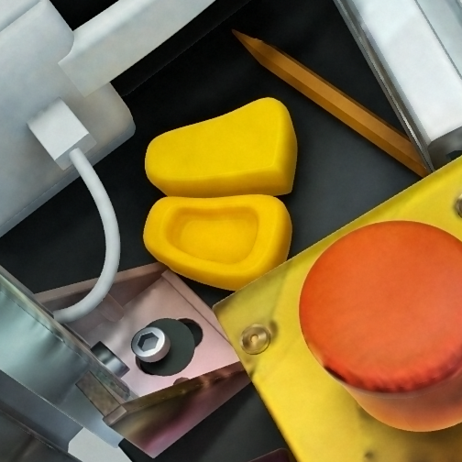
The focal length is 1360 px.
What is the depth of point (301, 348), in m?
0.31
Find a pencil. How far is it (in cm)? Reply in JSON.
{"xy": [398, 140], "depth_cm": 37.8}
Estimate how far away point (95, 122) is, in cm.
38.4
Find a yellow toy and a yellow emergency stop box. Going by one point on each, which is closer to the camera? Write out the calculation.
Yellow toy: pixel (219, 257), depth ≈ 38.0 cm
Yellow emergency stop box: pixel (413, 425), depth ≈ 27.9 cm
Depths: 27.9 < 38.0
Closer to the camera: yellow emergency stop box
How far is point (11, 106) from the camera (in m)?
0.36
